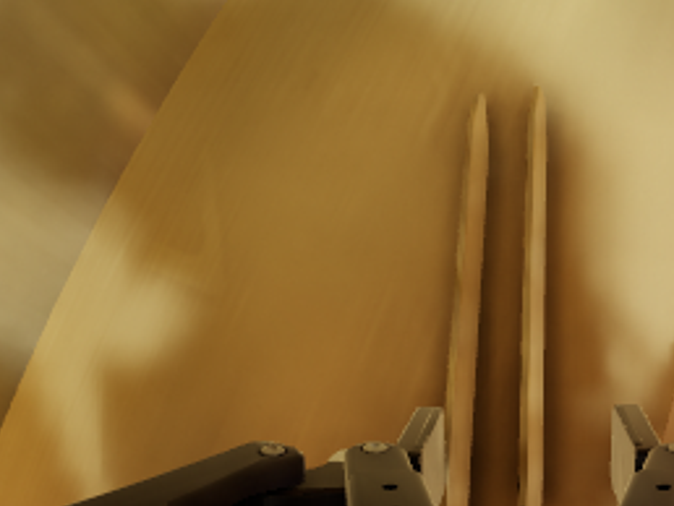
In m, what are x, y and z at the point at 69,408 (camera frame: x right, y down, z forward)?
(-0.118, 0.070, 0.307)

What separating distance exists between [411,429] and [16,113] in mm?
232

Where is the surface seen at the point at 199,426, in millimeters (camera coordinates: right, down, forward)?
(-53, 65, 269)

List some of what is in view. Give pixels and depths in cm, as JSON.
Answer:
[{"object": "light wooden utensil", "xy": [463, 421], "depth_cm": 21.1}]

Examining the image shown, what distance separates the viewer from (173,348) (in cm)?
29.1

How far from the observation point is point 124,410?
11.44 inches

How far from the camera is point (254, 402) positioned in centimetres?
26.2

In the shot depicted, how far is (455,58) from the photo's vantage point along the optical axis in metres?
0.283

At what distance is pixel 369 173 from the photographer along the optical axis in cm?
27.9

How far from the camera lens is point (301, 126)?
0.307 m

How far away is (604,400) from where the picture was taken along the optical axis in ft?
0.664

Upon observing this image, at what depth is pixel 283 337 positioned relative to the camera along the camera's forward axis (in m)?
0.267

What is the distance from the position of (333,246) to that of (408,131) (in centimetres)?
5.3
